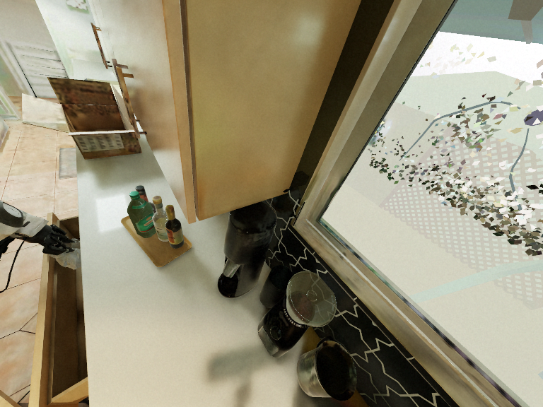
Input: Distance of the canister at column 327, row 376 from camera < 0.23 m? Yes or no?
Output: No
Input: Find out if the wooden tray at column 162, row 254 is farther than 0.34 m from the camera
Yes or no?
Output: Yes
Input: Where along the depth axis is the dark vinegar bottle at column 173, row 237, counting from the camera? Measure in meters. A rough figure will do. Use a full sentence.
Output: The estimated depth of the dark vinegar bottle at column 173, row 237 from the camera is 0.74 m.
